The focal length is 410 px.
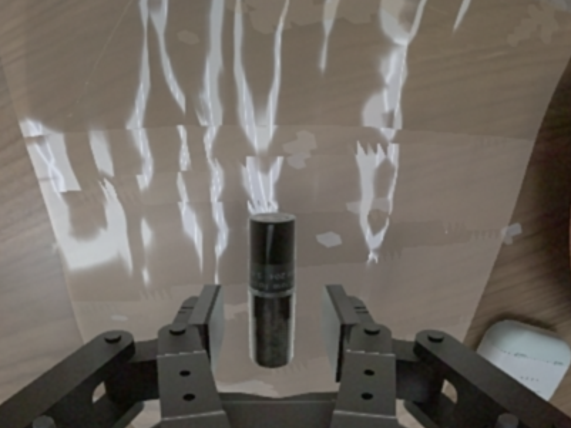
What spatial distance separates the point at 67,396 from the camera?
0.253 ft

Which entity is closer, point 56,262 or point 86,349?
point 86,349

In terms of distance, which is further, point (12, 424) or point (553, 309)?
point (553, 309)

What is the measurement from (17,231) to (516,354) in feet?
0.79

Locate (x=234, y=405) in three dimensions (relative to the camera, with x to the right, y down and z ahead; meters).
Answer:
(-0.011, 0.041, 0.080)

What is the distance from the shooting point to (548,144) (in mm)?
164

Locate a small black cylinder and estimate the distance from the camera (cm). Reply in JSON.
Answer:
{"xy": [279, 268], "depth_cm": 14.8}

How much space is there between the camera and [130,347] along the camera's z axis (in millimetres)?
102

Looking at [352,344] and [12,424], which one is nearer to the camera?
[12,424]

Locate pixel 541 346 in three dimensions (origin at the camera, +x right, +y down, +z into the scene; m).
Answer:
(0.126, 0.061, 0.164)

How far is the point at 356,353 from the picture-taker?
0.09 m

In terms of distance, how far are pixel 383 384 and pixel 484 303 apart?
126mm

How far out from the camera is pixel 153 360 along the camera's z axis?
104mm

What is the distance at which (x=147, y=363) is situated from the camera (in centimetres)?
10.3

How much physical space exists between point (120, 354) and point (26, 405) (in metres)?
0.03

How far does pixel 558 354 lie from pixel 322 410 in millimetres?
160

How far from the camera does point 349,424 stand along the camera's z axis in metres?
0.06

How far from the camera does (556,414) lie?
0.07 metres
